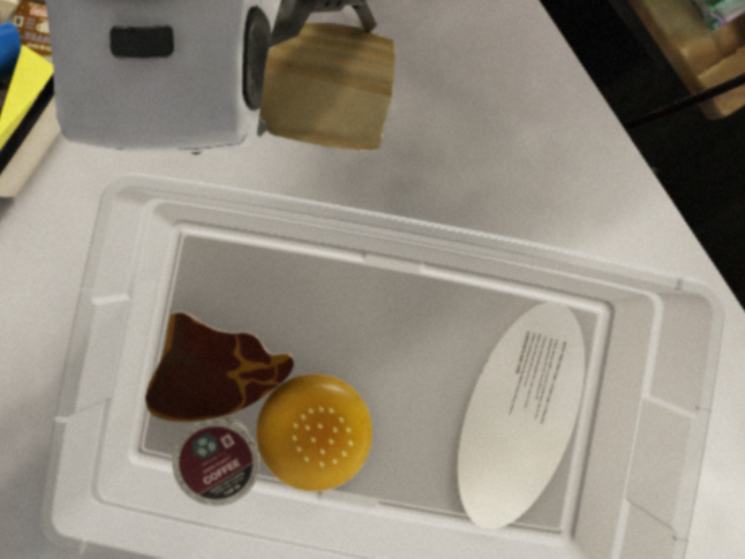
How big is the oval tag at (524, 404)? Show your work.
Real size ≈ 14.5 cm
Endpoints: (483, 528), (558, 303)
Size in the image = √((558 - 483)² + (528 - 303)²) = 237 px
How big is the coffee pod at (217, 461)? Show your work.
Real size ≈ 5.0 cm
Endpoints: (177, 482), (255, 443)
Size in the image = √((255 - 177)² + (482 - 443)²) = 87 px
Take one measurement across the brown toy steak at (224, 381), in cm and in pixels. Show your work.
Real size ≈ 6.8 cm
Endpoints: (160, 361), (266, 394)
Size in the image = √((266 - 160)² + (394 - 361)²) = 111 px
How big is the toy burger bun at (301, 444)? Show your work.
Real size ≈ 7.1 cm
Endpoints: (272, 474), (355, 391)
Size in the image = √((355 - 272)² + (474 - 391)²) = 117 px
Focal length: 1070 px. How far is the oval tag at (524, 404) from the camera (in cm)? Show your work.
Distance = focal length · real size / size in the image = 1070 · 14.5 / 237 = 65.5 cm
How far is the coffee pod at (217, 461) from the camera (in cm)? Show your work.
Distance = focal length · real size / size in the image = 1070 · 5.0 / 87 = 61.5 cm
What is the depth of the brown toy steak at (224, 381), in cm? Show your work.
Distance = focal length · real size / size in the image = 1070 · 6.8 / 111 = 65.5 cm
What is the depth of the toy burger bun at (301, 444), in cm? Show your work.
Distance = focal length · real size / size in the image = 1070 · 7.1 / 117 = 64.9 cm
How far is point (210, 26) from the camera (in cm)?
32.7
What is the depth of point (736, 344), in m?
0.667
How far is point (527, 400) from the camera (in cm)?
66.0
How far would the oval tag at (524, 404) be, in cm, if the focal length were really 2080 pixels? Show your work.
Distance = focal length · real size / size in the image = 2080 · 14.5 / 237 = 127.3 cm
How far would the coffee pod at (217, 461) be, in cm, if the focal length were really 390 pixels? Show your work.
Distance = focal length · real size / size in the image = 390 · 5.0 / 87 = 22.4 cm
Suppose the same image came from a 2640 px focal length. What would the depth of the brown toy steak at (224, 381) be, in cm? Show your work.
Distance = focal length · real size / size in the image = 2640 · 6.8 / 111 = 161.7 cm
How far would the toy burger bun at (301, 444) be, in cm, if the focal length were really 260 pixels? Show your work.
Distance = focal length · real size / size in the image = 260 · 7.1 / 117 = 15.8 cm
